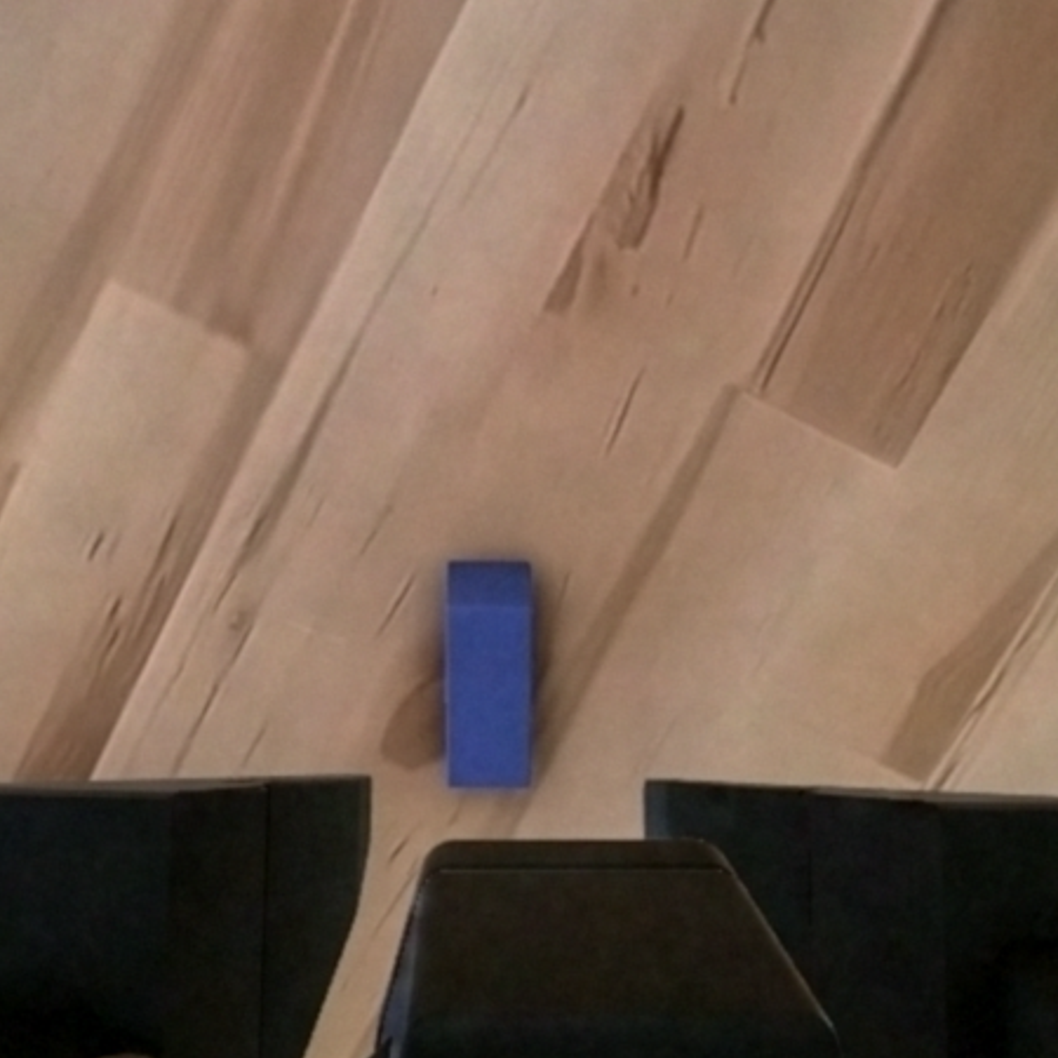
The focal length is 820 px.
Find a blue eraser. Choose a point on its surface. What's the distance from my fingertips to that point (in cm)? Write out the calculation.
Where the fingertips would meet: at (508, 796), depth ≈ 12.7 cm
Blue eraser: at (497, 633), depth ≈ 18.2 cm
Forward = object depth − fingertip depth = 18.2 − 12.7 = 5.5 cm
Right of the fingertips ≈ 0.0 cm
Down from the fingertips ≈ -1.1 cm
Total distance = √(forward² + right² + down²) = √(5.5² + 0.0² + (-1.1)²) = 5.6 cm
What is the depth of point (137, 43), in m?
0.174
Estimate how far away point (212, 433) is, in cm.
18.5
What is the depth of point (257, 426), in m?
0.185
